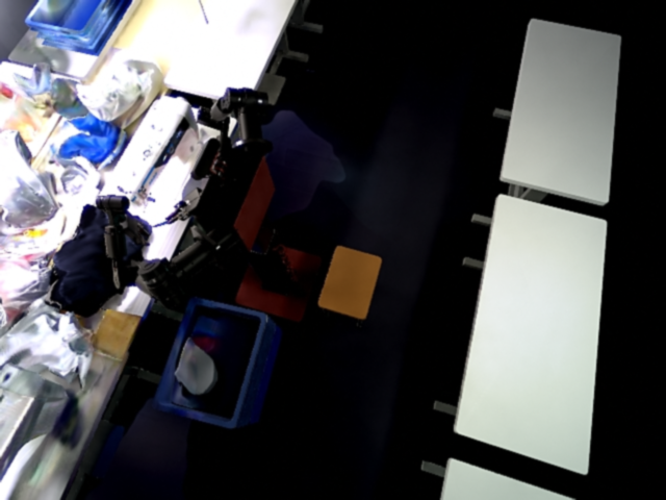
estimated depth of pixel (205, 341):
2.1 m.
viewer distance to the white bag @ (135, 83):
2.2 m.
depth reading for the stool @ (351, 277):
2.3 m.
the white sewing machine @ (174, 120) z distance from camera:
2.0 m.
Euclidean the white bag @ (135, 83)–the blue plastic crate @ (191, 319):
1.3 m.
direct distance the stool @ (351, 277)–the white sewing machine @ (174, 120):
1.2 m.
